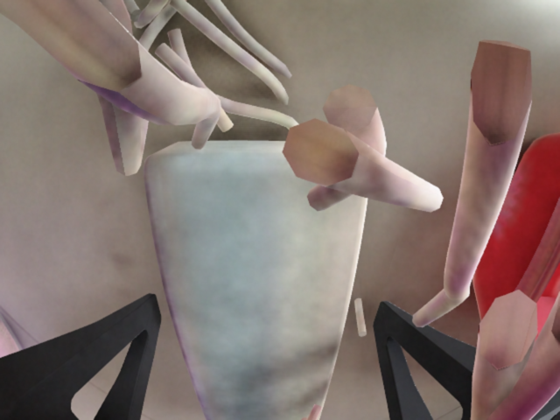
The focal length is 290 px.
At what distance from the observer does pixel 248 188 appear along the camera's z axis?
7.1 centimetres

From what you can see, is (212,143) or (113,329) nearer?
(113,329)

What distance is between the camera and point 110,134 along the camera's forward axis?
2.6 cm

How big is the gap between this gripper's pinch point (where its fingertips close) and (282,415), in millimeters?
62

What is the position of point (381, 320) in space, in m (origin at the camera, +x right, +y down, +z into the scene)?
(0.040, 0.043, 0.101)

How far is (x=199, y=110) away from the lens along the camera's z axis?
0.02 m

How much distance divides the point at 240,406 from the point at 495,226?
14.9cm

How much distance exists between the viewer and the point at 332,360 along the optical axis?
0.10 m

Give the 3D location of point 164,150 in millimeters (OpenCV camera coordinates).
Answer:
(-33, -17, 77)

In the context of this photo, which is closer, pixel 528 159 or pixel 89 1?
pixel 89 1

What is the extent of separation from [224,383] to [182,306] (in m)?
0.05

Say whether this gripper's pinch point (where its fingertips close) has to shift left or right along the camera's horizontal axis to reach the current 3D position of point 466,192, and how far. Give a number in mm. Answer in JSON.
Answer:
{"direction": "right", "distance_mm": 18}

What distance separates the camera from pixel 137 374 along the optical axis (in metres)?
0.08

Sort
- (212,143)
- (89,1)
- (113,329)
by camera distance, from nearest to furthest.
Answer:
1. (89,1)
2. (113,329)
3. (212,143)

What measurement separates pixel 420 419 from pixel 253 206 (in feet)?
0.30

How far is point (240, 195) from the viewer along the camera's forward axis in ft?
0.24

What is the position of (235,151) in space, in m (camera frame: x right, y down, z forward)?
(-0.011, -0.015, 0.073)

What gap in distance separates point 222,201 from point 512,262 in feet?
0.39

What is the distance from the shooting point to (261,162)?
7.0cm

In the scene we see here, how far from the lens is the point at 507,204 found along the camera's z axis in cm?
10.5

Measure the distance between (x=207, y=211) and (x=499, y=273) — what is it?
123 mm

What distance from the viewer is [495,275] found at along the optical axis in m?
0.10

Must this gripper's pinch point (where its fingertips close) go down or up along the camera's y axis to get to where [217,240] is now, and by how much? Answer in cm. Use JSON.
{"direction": "up", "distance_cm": 3.2}

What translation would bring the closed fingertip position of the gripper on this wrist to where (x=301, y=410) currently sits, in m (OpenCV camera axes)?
(0.015, 0.056, 0.009)

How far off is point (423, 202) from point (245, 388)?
0.11 metres

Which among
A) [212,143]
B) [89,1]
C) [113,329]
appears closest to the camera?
[89,1]

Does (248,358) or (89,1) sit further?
(248,358)
